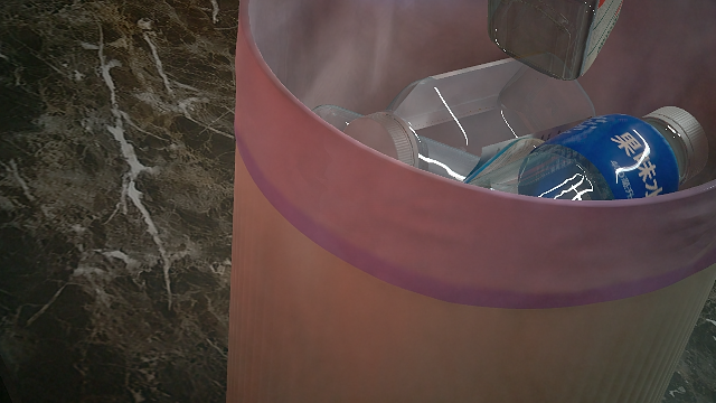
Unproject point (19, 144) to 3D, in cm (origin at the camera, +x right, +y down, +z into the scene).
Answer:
(-23.4, -3.9, 116.1)

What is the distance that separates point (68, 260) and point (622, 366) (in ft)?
1.414

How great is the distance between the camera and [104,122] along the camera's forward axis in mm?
1197

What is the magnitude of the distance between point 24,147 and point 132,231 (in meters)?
0.114

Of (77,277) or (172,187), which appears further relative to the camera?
(172,187)

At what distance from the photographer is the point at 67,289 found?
105.0cm

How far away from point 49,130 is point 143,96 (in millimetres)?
82

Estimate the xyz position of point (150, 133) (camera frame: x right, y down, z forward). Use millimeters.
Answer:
(-147, -48, 1194)

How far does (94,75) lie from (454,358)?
0.574 meters

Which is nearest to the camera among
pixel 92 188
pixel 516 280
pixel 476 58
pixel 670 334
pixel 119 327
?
pixel 516 280

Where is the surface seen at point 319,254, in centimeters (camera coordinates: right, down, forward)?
(-1.7, 2.4, 74.6)

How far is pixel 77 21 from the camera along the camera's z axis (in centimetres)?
129.7

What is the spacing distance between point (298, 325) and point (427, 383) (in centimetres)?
6.8

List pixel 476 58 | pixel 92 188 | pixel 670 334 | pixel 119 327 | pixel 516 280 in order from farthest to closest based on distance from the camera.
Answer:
1. pixel 92 188
2. pixel 119 327
3. pixel 476 58
4. pixel 670 334
5. pixel 516 280

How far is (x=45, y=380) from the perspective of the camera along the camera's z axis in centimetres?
98.4

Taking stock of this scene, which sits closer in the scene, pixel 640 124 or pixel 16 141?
pixel 640 124

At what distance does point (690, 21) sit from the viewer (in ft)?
2.834

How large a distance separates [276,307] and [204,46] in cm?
53.8

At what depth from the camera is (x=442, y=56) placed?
926 mm

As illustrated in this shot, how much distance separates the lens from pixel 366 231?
718 millimetres

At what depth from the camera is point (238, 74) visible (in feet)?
2.533

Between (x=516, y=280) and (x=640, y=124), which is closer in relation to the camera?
(x=516, y=280)

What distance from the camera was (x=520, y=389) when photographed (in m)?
0.757
